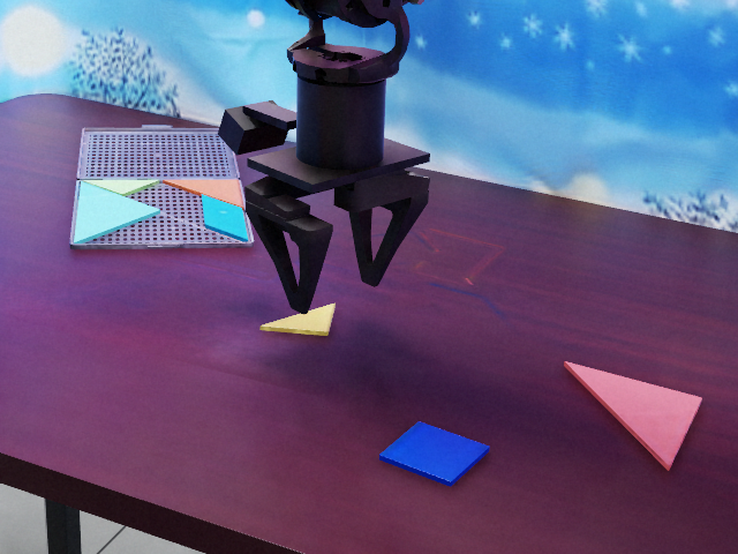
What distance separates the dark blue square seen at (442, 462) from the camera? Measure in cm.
75.1

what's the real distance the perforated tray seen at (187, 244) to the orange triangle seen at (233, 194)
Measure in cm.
11.6

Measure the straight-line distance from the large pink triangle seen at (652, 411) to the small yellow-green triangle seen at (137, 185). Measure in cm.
52.7

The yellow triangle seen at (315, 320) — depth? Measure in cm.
91.1

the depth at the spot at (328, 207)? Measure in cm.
112.5

